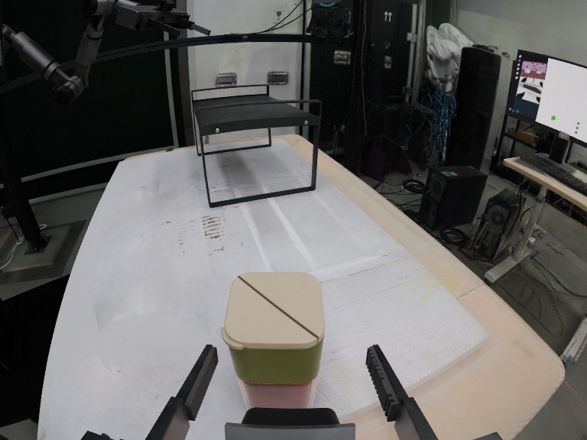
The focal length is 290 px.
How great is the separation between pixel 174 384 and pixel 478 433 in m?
0.31

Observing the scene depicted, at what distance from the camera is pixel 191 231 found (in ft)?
1.49

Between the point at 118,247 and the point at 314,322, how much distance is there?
38.8cm

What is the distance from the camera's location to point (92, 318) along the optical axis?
0.945 feet

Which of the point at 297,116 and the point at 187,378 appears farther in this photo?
the point at 297,116

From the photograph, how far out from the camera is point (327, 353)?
27.5 cm

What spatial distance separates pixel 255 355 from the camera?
0.15 m

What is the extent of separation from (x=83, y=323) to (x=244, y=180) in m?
0.43

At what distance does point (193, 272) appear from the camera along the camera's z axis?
37.4 centimetres

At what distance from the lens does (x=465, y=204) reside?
5.284 ft

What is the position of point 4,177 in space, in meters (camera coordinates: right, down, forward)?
(-1.625, -0.238, 1.054)

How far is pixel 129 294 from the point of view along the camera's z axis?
0.33 m

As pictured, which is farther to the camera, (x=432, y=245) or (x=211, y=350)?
(x=432, y=245)

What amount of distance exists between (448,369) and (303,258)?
239mm

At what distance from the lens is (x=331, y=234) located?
0.45m

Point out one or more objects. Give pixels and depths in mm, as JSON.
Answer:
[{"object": "green container", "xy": [283, 324], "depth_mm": 159}, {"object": "small black metal shelf", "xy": [251, 114], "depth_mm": 514}, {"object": "desk", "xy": [573, 232], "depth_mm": 965}, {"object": "keyboard", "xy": [547, 166], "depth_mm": 890}, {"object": "computer", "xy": [459, 197], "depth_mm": 1563}]

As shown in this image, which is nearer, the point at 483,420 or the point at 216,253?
the point at 483,420

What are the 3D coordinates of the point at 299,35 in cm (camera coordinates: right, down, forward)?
(3.2, -90.9, 124.3)
